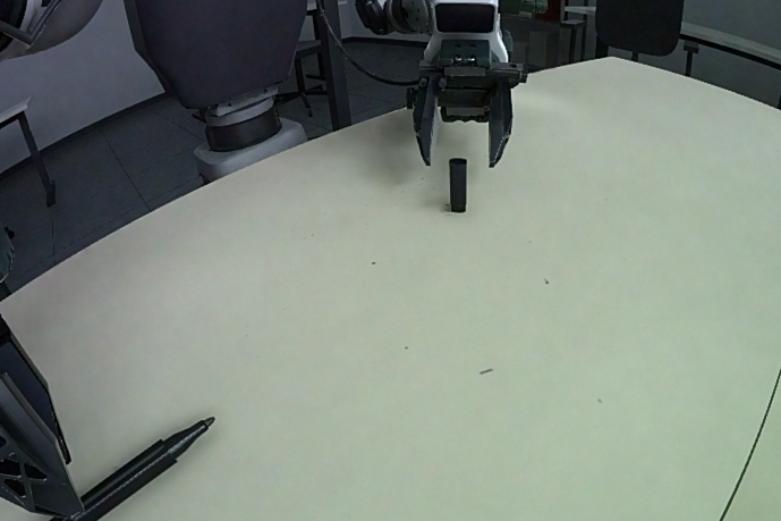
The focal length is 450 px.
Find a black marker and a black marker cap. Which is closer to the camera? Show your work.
Black marker: pixel (147, 472), depth ≈ 13.4 cm
Black marker cap: pixel (456, 190), depth ≈ 26.2 cm
Compare the depths: 13.4 < 26.2
Closer to the camera: black marker
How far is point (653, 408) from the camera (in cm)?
16.0
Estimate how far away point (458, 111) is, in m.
0.321
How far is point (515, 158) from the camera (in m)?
0.336
